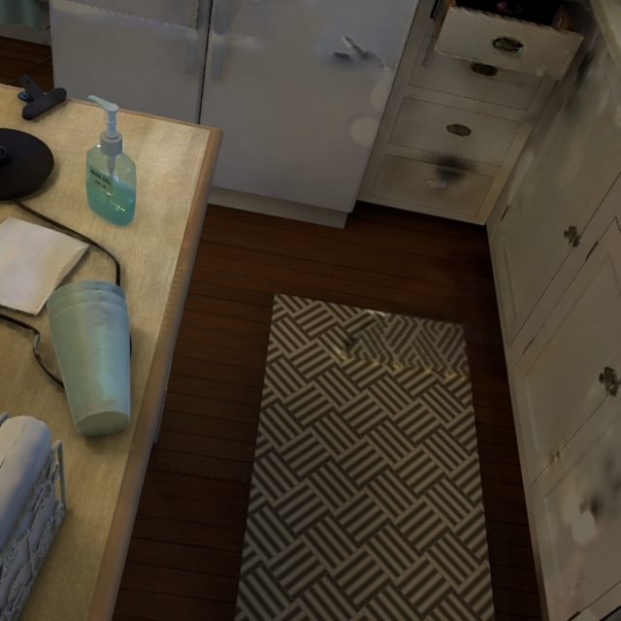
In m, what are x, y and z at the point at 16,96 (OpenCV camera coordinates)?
(-0.455, -0.332, 1.176)

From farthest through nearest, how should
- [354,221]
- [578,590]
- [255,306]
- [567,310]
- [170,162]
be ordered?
[354,221] > [255,306] > [567,310] > [578,590] > [170,162]

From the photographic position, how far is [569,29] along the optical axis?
189.8 centimetres

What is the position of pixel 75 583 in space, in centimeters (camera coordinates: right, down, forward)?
(-22.3, 25.9, 71.9)

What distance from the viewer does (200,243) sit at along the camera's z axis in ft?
7.62

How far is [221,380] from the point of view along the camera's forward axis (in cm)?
200.6

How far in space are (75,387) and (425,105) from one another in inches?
67.02

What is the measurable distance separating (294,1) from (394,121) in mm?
520

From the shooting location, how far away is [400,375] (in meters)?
2.13

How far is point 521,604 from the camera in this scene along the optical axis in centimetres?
176.2

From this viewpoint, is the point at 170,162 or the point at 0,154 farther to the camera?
the point at 170,162

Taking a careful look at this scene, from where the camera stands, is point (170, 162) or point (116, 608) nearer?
point (170, 162)

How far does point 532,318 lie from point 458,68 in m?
0.74

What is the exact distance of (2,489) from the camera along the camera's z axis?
1.917 feet

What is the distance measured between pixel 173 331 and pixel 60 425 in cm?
18.6

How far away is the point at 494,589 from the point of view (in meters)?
1.77

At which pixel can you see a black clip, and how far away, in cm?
(41, 105), 115.1 cm

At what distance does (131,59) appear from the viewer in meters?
2.06

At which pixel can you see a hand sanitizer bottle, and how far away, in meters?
(107,200), 1.005 meters
